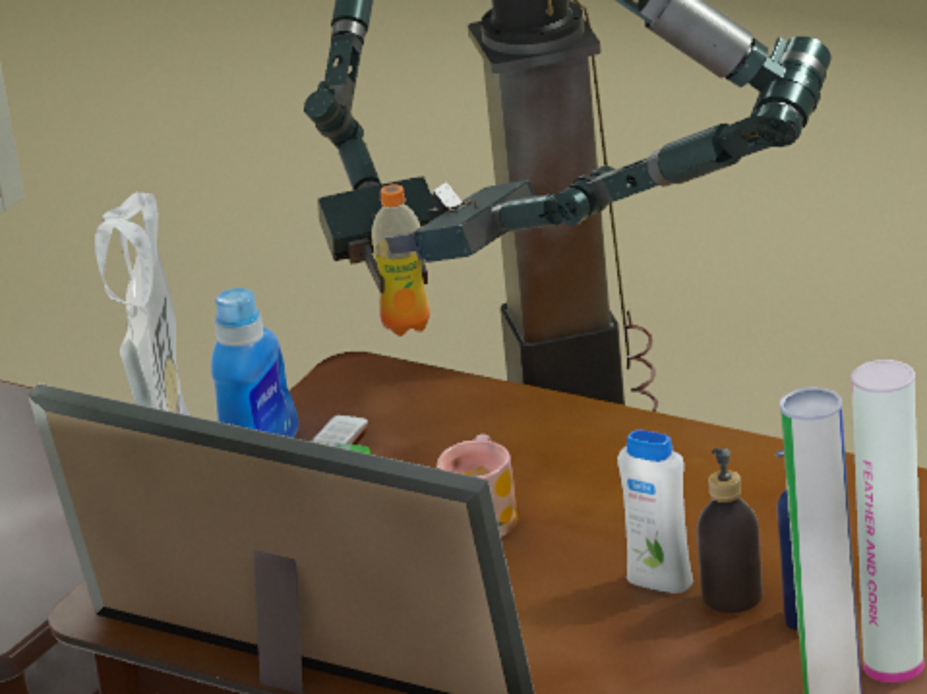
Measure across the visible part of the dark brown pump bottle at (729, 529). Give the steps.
Actual size ≈ 7.3 cm
Endpoints: (697, 532), (758, 528)
Apparent size = √((758 - 697)² + (532 - 528)²) = 61 px
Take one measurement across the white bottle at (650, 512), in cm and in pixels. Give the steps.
Actual size ≈ 7.3 cm
Endpoints: (625, 514), (682, 510)
Apparent size = √((682 - 625)² + (514 - 510)²) = 57 px
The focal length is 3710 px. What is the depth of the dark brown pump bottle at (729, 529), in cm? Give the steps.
Depth = focal length · actual size / apparent size = 3710 · 7.3 / 61 = 444.0 cm
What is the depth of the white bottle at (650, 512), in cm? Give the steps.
Depth = focal length · actual size / apparent size = 3710 · 7.3 / 57 = 475.1 cm
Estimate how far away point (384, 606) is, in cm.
436.0
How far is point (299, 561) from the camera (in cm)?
439.3
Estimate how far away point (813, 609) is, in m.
4.223
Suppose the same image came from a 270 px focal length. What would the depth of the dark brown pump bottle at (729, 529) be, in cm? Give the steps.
Depth = focal length · actual size / apparent size = 270 · 7.3 / 61 = 32.3 cm
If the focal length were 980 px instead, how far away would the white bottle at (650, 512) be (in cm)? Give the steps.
Depth = focal length · actual size / apparent size = 980 · 7.3 / 57 = 125.5 cm
